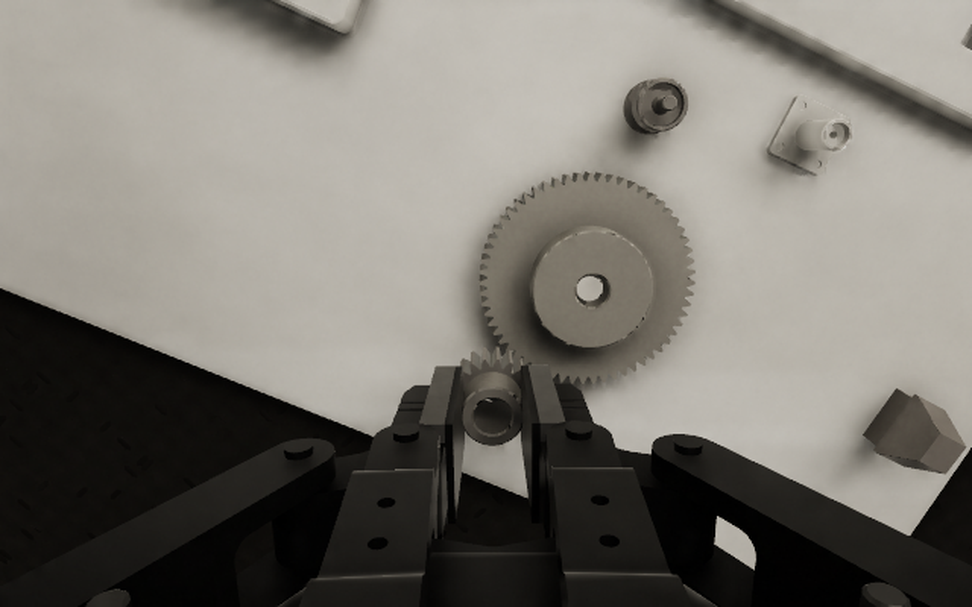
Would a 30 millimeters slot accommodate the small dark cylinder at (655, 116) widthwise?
Yep
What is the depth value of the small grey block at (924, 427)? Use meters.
Approx. 0.183 meters
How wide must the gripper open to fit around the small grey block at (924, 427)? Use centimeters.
Approx. 2.6 centimeters
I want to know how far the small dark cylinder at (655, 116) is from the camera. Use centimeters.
Approx. 16.9 centimeters
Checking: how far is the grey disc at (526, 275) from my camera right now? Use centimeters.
Approx. 18.3 centimeters
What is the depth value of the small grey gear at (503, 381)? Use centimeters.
Approx. 15.6 centimeters
